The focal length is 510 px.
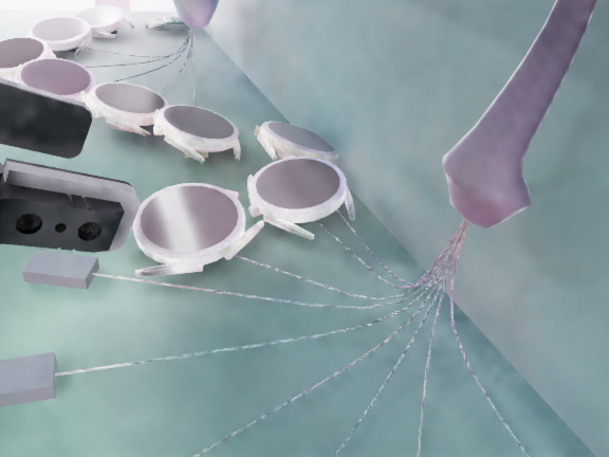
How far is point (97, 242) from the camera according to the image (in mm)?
144

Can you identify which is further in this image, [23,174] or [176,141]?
[176,141]

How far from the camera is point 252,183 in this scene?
0.243 metres

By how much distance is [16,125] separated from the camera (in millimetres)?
180

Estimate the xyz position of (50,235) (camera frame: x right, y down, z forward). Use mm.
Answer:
(-69, 2, 134)

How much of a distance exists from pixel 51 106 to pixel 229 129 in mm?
117

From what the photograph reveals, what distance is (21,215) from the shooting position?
0.127 meters

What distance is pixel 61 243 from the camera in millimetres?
138

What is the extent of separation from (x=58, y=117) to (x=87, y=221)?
0.231 feet

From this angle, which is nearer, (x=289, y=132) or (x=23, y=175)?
(x=23, y=175)

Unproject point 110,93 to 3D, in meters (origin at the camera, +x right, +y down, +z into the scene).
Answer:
(-0.115, -0.080, 0.295)

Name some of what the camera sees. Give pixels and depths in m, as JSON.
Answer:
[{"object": "watch", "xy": [185, 223], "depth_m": 0.205}]

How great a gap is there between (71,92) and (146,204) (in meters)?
0.140

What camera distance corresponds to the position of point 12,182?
128 millimetres

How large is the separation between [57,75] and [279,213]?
189 mm

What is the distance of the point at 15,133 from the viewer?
181 mm

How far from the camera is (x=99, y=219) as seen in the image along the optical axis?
14.0cm

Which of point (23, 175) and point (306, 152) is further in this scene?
point (306, 152)
